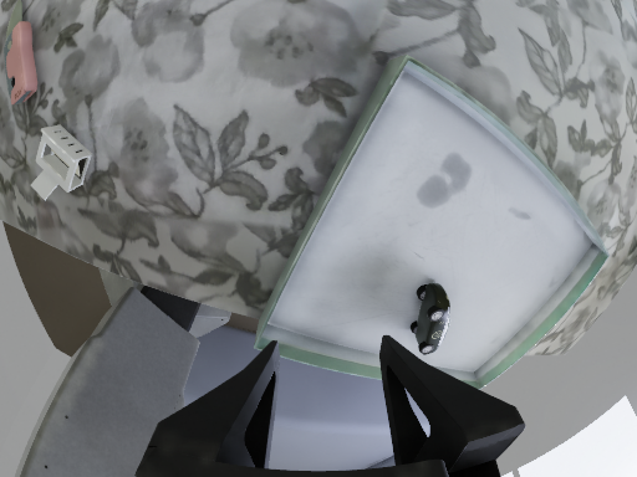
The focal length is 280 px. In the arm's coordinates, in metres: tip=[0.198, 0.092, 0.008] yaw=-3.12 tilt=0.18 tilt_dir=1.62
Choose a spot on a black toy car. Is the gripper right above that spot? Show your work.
Black toy car: pixel (438, 298)
Going straight down, the gripper lands at: (325, 249)
Error right in the picture: about 0.085 m
Error up in the picture: about -0.029 m
Picture right, in the arm's axes = (cos(yaw), sin(yaw)) = (cos(-3.12), sin(-3.12)) = (-1.000, -0.022)
Picture up, in the arm's axes = (-sin(yaw), cos(yaw)) = (0.022, -1.000)
Move = error right * picture right + error up * picture up = 0.085 * (-1.000, -0.022) + (-0.029) * (0.022, -1.000) = (-0.086, 0.027) m
Target = tip + move = (0.198, 0.092) + (-0.086, 0.027) = (0.112, 0.119) m
Length of the move = sqrt((-0.086)^2 + 0.027^2) = 0.090 m
Lined up (within 0.02 m)? 0.090 >= 0.02, so no
